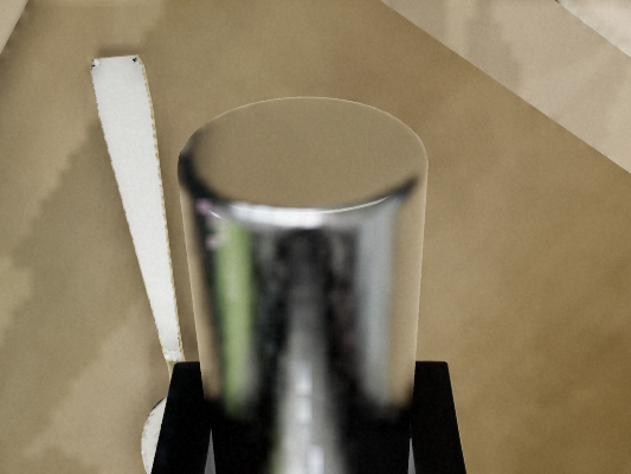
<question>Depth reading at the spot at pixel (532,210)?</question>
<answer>243 mm</answer>
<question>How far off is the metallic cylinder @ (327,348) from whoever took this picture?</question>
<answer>106 mm</answer>
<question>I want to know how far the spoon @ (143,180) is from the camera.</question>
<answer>231 mm</answer>
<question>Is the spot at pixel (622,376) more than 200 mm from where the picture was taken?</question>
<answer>yes</answer>
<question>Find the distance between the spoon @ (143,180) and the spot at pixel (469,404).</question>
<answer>127 mm</answer>
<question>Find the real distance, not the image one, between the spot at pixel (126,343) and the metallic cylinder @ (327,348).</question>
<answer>175 mm</answer>
